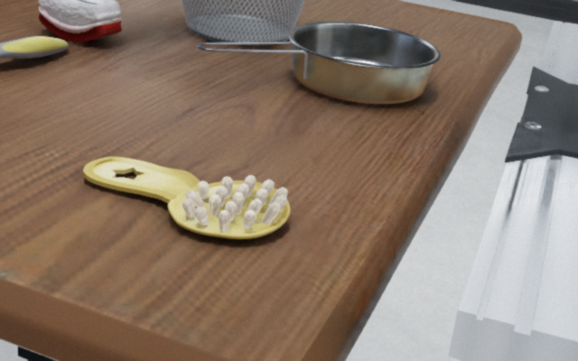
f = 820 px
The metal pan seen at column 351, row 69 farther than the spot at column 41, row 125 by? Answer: About 73 millimeters further away.
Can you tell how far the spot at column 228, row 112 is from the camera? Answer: Estimated at 495 millimeters.
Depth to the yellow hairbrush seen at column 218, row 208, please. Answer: Roughly 359 millimeters.
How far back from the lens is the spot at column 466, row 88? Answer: It's roughly 589 millimeters from the lens.
